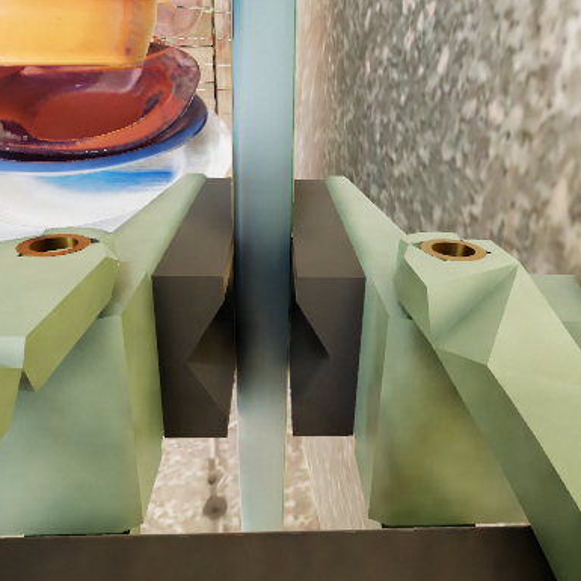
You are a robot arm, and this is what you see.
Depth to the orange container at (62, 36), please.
roughly 34.1 cm
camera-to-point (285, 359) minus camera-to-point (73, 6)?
roughly -25.4 cm
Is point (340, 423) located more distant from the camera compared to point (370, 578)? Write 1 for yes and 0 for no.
1
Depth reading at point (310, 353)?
roughly 6.8 cm
